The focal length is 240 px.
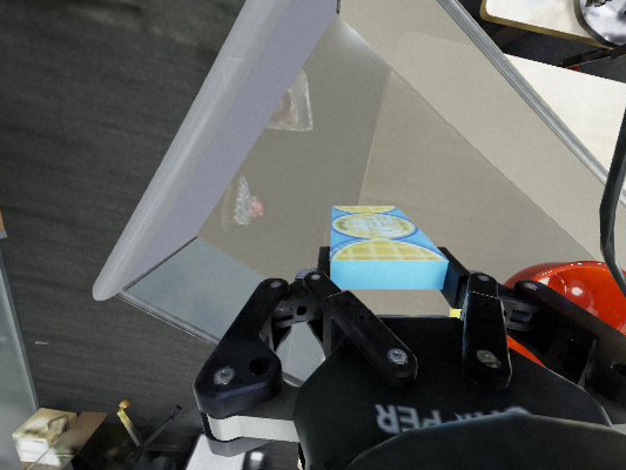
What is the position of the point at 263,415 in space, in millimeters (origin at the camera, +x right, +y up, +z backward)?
(-13, -50, -69)

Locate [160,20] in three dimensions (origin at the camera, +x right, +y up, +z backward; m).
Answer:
(-0.642, 0.924, -1.117)

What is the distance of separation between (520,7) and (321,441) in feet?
2.12

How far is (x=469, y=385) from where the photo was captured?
0.06m

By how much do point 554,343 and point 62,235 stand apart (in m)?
2.08

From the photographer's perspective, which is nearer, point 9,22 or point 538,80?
point 538,80

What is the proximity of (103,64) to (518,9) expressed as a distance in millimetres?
1570

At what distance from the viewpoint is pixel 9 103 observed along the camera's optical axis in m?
1.30

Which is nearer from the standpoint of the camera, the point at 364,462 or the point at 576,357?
the point at 364,462

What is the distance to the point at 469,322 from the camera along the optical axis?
79mm

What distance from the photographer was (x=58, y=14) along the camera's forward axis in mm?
1148

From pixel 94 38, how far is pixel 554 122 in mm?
1699

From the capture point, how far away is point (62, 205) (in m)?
1.46

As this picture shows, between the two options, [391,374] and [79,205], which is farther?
[79,205]

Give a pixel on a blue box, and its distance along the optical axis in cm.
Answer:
[358,260], 13.7 cm

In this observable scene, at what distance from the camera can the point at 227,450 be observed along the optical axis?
0.243 ft

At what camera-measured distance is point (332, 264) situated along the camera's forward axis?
0.14 m

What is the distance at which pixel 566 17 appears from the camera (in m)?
0.38
